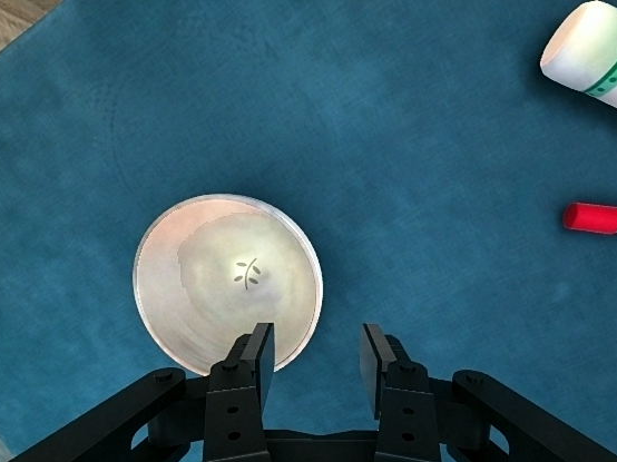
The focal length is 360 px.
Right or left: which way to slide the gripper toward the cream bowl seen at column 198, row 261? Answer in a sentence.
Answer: The cream bowl seen at column 198, row 261 is positioned to the gripper's left.
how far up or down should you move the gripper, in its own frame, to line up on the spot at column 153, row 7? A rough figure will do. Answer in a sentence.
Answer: In the end effector frame, the vertical misalignment between the approach axis and the spot at column 153, row 7 is 18 cm up.
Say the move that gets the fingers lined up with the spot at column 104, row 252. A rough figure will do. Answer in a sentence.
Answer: To center the spot at column 104, row 252 on the tool axis, the gripper moves 16 cm left and 2 cm up.
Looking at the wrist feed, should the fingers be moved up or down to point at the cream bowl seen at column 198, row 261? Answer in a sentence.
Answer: In the camera picture, the vertical way to aim at the cream bowl seen at column 198, row 261 is up.
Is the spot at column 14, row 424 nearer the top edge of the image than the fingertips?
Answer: No.
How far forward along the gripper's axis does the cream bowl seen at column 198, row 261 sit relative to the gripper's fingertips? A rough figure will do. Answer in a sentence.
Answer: Looking down the gripper's axis, the fingertips are behind the cream bowl seen at column 198, row 261 by 11 cm.
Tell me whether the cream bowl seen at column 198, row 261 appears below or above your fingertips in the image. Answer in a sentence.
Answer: The cream bowl seen at column 198, row 261 appears above the fingertips in the image.
